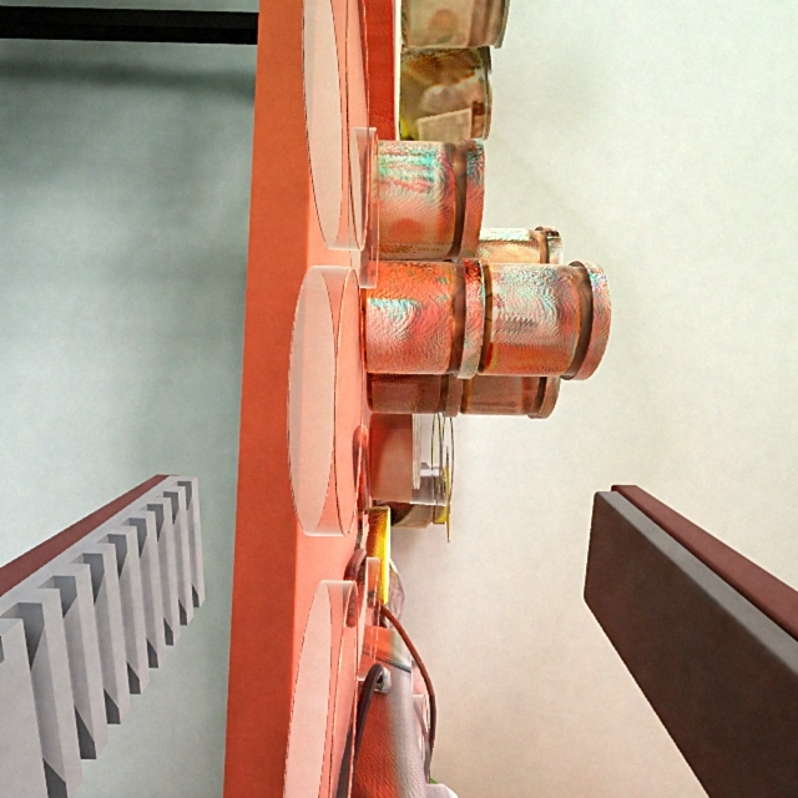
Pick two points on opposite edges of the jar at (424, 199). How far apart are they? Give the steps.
Actual size ≈ 5.9 cm
Edge pixels: (379, 199), (466, 199)
Size in pixels = 466 - 379 = 87 px
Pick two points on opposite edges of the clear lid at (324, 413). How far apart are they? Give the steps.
Actual size ≈ 7.7 cm
Edge pixels: (321, 535), (328, 265)
Size in pixels = √((328 - 321)² + (535 - 265)²) = 270 px
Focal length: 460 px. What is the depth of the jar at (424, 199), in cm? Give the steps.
Distance from the camera = focal length × actual size / size in pixels = 460 × 5.9 / 87 = 31.2 cm
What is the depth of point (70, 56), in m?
0.745
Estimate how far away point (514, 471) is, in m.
0.693
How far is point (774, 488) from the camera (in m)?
0.693
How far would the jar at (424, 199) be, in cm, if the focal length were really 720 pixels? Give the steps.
Distance from the camera = focal length × actual size / size in pixels = 720 × 5.9 / 87 = 48.8 cm
